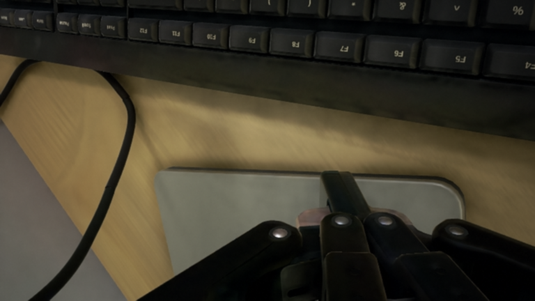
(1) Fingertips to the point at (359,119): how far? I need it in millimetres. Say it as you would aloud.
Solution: fifty-four millimetres
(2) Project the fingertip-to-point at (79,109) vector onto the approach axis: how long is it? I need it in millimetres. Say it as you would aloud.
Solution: one hundred sixty-two millimetres
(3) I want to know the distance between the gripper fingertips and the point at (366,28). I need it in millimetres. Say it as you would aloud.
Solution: sixty-seven millimetres
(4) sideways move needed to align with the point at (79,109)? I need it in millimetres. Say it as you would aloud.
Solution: left by one hundred fifty-seven millimetres
